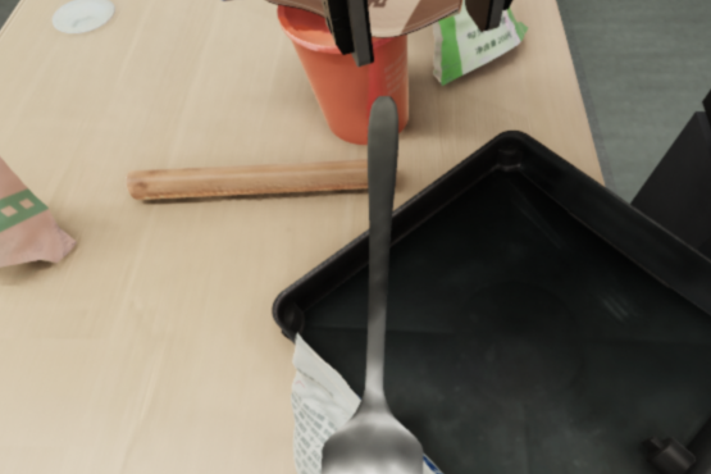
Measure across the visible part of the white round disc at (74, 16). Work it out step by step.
True size: about 7.5 cm
Endpoints: (53, 24), (113, 4)
Apparent size = sqrt((113 - 53)^2 + (24 - 4)^2) = 63 px
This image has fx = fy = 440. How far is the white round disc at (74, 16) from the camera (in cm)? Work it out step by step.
Depth = focal length * true size / apparent size = 440 * 7.5 / 63 = 52.4 cm
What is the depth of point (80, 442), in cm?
32.0
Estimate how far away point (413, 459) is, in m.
0.106
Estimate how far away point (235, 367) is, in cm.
34.5
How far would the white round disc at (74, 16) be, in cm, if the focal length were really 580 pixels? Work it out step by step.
Depth = focal length * true size / apparent size = 580 * 7.5 / 63 = 69.0 cm
